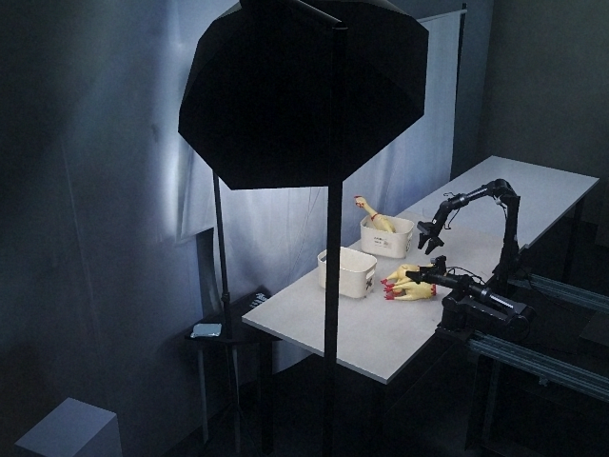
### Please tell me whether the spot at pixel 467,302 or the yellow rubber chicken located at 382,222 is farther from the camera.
the yellow rubber chicken located at 382,222

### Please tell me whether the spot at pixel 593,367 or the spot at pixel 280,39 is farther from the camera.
the spot at pixel 593,367

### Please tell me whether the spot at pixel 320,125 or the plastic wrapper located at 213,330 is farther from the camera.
the plastic wrapper located at 213,330

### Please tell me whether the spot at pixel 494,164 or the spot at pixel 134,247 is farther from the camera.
the spot at pixel 494,164

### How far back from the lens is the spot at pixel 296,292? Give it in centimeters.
307 cm

